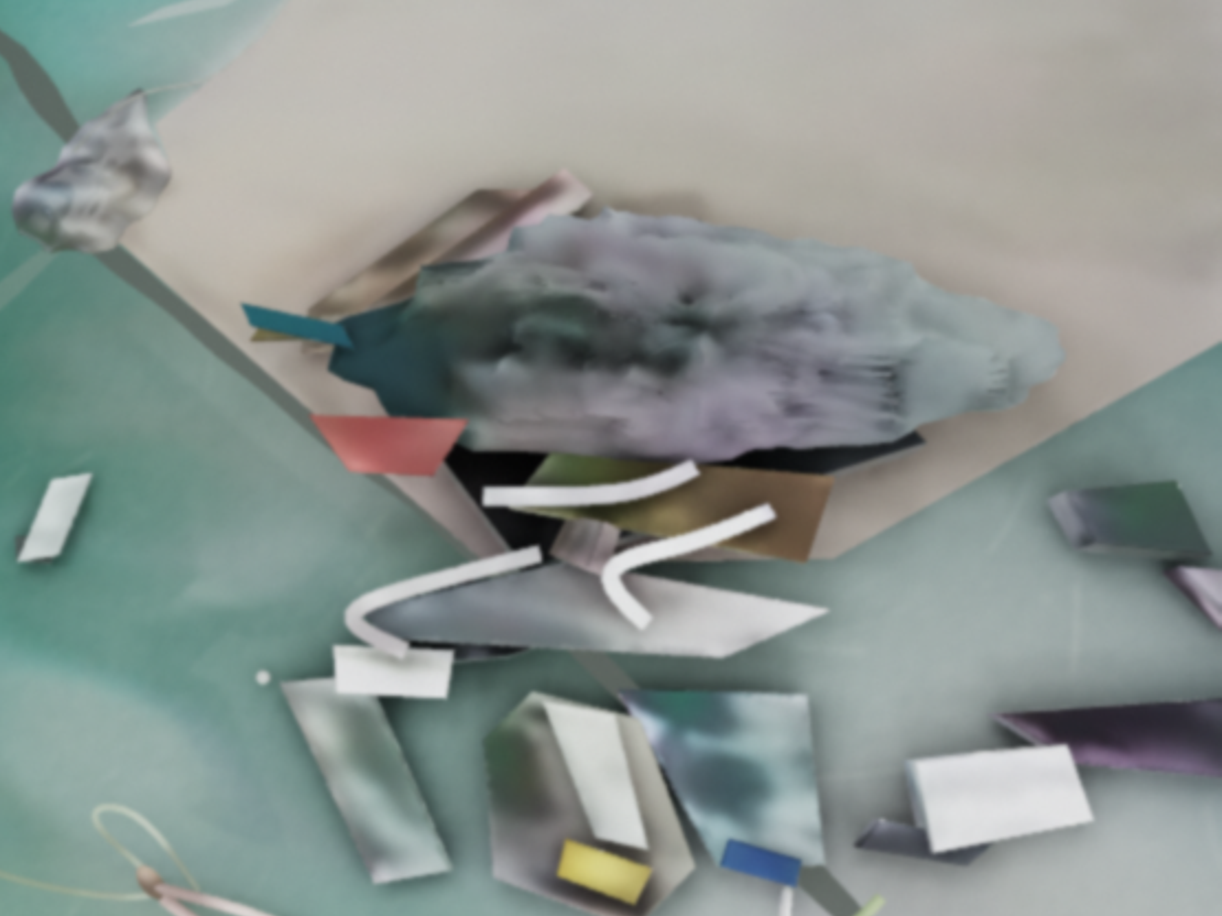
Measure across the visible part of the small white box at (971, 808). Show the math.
Real size ≈ 4.7 cm
Opposite edges: (965, 753), (977, 858)
Size in the image = √((977 - 965)² + (858 - 753)²) = 106 px
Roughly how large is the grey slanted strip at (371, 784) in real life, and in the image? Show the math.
Real size ≈ 10.1 cm
Opposite edges: (322, 678), (414, 876)
Size in the image = √((414 - 322)² + (876 - 678)²) = 218 px
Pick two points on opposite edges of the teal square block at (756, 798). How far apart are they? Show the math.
Real size ≈ 6.1 cm
Opposite edges: (698, 832), (814, 766)
Size in the image = √((814 - 698)² + (832 - 766)²) = 133 px
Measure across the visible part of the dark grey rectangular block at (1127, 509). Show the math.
Real size ≈ 3.4 cm
Opposite edges: (1125, 484), (1132, 554)
Size in the image = √((1132 - 1125)² + (554 - 484)²) = 70 px
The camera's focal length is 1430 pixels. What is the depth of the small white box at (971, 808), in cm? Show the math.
Distance from the camera = focal length · real size / size in the image = 1430 · 4.7 / 106 = 63.4 cm
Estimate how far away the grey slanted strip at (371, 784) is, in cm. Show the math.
Distance from the camera = focal length · real size / size in the image = 1430 · 10.1 / 218 = 66.3 cm
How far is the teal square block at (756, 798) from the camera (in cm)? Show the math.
Distance from the camera = focal length · real size / size in the image = 1430 · 6.1 / 133 = 65.6 cm
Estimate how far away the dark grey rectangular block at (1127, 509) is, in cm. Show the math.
Distance from the camera = focal length · real size / size in the image = 1430 · 3.4 / 70 = 69.5 cm
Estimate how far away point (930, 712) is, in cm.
67.9
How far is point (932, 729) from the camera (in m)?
0.677
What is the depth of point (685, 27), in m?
0.749
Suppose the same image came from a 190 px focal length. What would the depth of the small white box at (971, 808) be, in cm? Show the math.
Distance from the camera = focal length · real size / size in the image = 190 · 4.7 / 106 = 8.4 cm
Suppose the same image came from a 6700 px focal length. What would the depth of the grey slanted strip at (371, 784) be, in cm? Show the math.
Distance from the camera = focal length · real size / size in the image = 6700 · 10.1 / 218 = 310.4 cm
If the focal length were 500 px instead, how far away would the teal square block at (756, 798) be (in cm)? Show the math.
Distance from the camera = focal length · real size / size in the image = 500 · 6.1 / 133 = 22.9 cm
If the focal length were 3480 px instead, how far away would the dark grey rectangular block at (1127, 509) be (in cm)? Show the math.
Distance from the camera = focal length · real size / size in the image = 3480 · 3.4 / 70 = 169.0 cm
